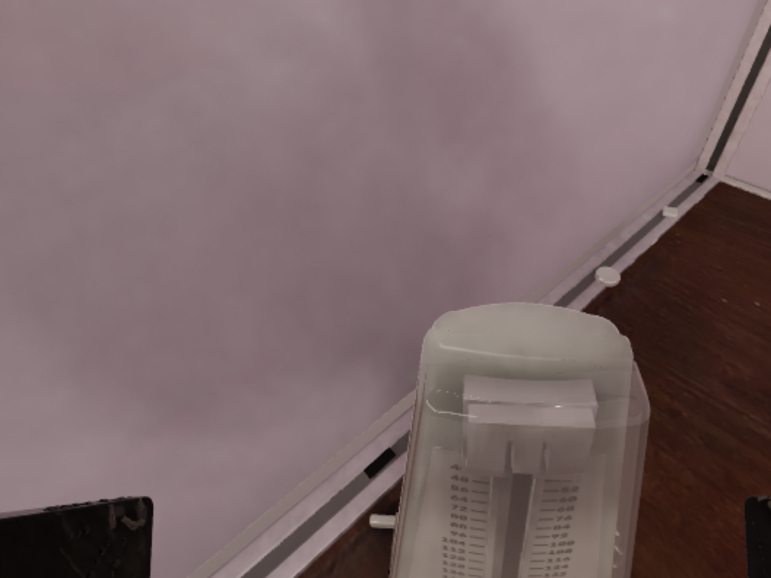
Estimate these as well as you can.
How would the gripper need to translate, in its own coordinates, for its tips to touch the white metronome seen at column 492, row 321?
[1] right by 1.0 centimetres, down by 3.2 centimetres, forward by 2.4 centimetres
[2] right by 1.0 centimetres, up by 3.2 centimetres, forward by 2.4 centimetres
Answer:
[2]
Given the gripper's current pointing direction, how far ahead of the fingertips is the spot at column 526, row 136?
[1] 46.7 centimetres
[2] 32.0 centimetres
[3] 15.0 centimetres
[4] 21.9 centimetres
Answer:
[3]
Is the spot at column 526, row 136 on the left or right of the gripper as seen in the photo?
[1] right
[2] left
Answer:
[1]
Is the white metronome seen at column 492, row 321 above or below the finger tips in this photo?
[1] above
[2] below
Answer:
[1]
